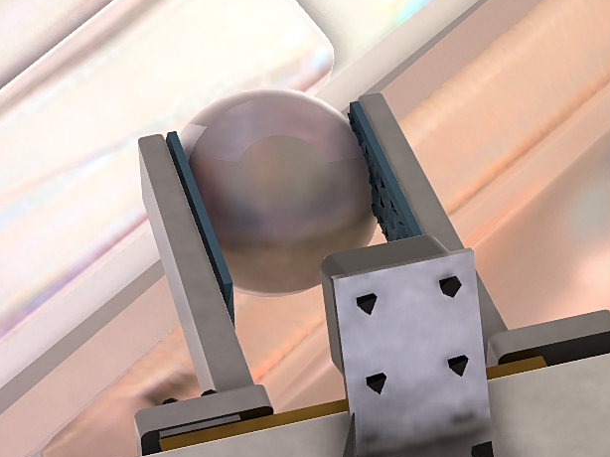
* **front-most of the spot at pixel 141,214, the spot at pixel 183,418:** The spot at pixel 183,418.
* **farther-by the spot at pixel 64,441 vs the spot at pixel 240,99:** 6 inches.
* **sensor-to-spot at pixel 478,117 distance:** 27 inches.
